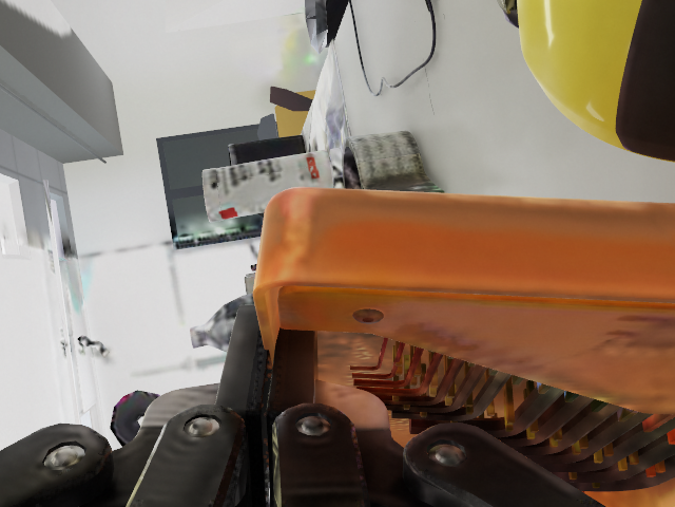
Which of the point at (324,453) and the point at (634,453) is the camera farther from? point at (634,453)
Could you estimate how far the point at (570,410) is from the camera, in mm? 166
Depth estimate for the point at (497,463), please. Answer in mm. 98
